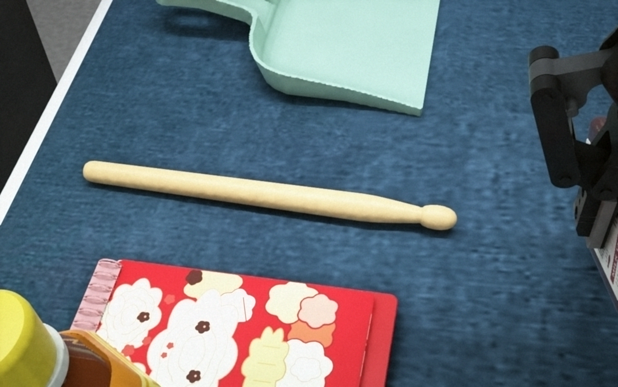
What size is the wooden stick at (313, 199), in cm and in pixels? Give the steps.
True size: about 23.6 cm
Edges: (84, 167), (456, 220)
Apparent size = sqrt((456 - 84)^2 + (220 - 167)^2) = 376 px
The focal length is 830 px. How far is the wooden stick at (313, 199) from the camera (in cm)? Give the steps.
Distance = focal length * true size / apparent size = 830 * 23.6 / 376 = 52.1 cm
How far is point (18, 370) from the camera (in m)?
0.22
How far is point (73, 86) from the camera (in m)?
0.60
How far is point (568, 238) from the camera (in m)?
0.49
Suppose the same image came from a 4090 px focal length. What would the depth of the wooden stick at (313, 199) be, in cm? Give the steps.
Distance = focal length * true size / apparent size = 4090 * 23.6 / 376 = 256.7 cm
